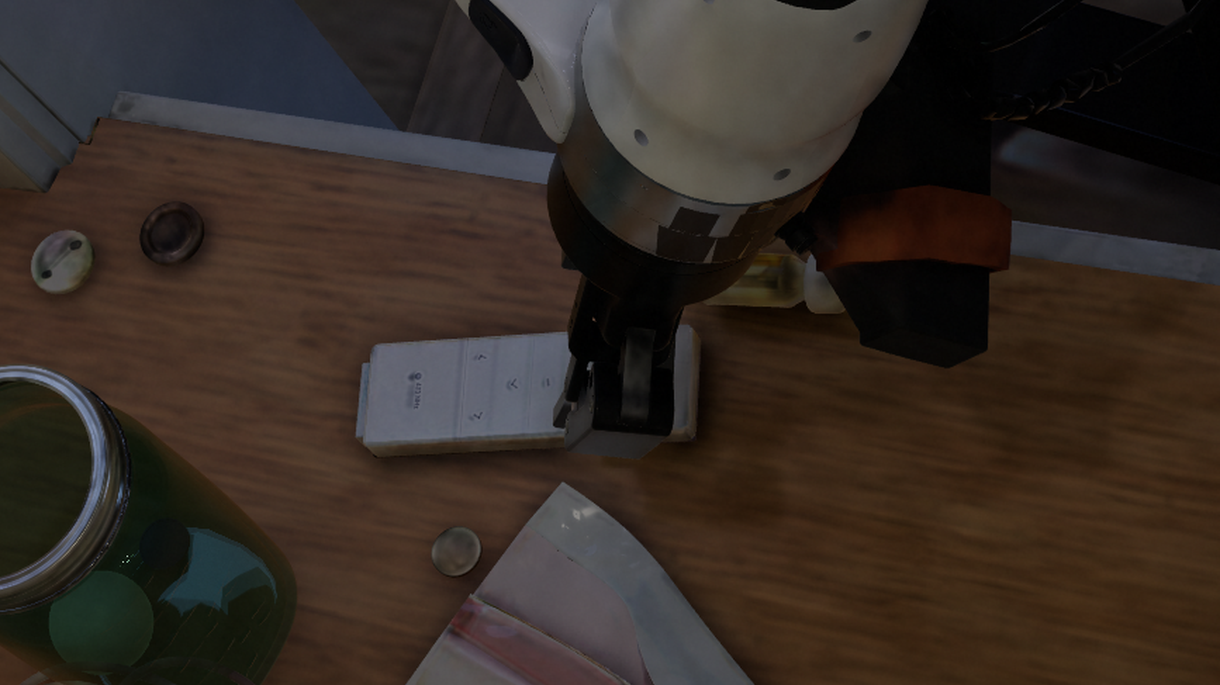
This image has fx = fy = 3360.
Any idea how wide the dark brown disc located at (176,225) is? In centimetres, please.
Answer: Around 3 cm across.
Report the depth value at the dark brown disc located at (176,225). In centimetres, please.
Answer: Depth: 137 cm.
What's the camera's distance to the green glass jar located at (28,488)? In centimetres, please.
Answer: The camera is 125 cm from the green glass jar located at (28,488).
